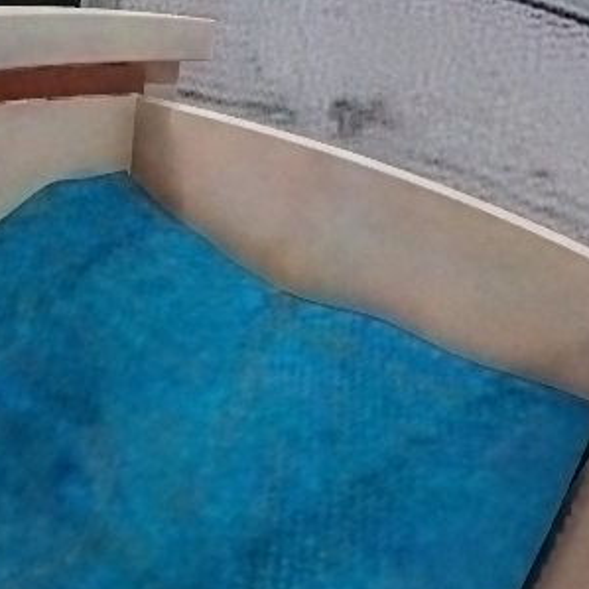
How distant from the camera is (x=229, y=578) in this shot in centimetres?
6.3

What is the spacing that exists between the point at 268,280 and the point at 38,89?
8.8cm

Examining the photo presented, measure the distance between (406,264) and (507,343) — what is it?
0.020m

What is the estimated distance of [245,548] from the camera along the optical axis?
0.215ft

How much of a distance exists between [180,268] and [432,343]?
4.5cm

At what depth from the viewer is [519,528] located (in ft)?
0.210

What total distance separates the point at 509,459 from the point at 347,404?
2.4cm

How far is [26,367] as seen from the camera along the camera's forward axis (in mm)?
82

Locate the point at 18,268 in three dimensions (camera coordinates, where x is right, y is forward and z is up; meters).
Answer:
(-0.047, 0.092, 0.005)

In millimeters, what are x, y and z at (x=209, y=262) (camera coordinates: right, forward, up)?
(-15, 105, 6)

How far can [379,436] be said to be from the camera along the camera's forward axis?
7.8 centimetres

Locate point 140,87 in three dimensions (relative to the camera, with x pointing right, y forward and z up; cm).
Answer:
(-3.2, 11.9, 4.6)

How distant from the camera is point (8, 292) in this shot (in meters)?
0.089

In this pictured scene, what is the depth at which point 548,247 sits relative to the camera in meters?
0.076

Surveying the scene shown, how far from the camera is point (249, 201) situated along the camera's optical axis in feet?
0.342

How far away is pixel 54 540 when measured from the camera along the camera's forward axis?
6.6 cm
